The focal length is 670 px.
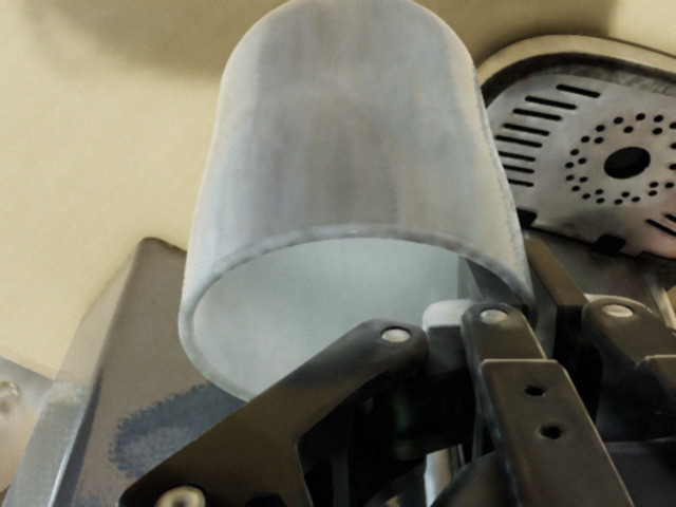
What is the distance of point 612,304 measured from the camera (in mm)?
119

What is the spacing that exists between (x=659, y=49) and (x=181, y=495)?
294mm

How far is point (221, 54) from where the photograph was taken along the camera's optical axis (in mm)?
304

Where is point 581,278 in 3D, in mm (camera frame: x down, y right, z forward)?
(13, 123, 339)

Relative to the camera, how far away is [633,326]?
0.110 m

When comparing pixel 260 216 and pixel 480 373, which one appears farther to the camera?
pixel 260 216

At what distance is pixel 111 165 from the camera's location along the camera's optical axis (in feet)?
1.167

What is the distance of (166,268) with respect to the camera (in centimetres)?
38.5

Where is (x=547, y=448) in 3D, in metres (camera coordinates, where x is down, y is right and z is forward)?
(0.023, 0.024, 0.078)

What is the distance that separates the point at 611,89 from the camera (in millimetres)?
287

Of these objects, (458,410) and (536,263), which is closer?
(458,410)

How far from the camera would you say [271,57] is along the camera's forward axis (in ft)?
0.512

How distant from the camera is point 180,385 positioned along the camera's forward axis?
346 millimetres

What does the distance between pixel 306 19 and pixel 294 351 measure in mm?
84

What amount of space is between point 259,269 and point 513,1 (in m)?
0.174

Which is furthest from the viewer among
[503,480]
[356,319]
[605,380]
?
[356,319]

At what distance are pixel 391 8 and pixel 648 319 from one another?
0.309ft

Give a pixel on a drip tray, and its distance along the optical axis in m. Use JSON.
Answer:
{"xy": [552, 212], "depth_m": 0.344}
